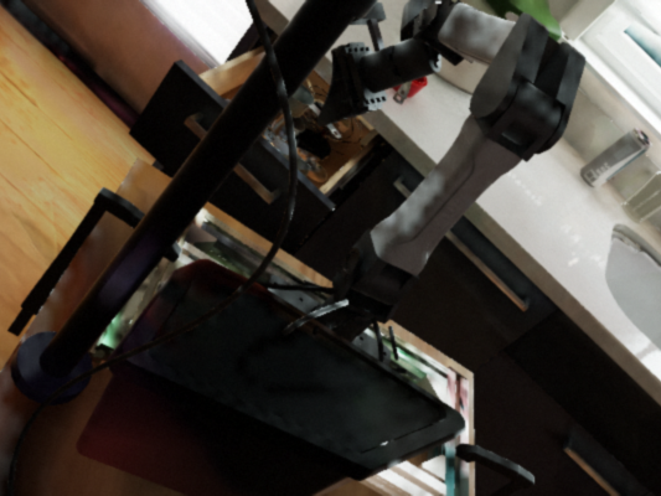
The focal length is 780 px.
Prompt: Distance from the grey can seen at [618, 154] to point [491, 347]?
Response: 563 millimeters

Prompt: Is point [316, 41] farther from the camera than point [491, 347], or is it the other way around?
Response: point [491, 347]

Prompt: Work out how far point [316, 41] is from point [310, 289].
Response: 401 millimeters

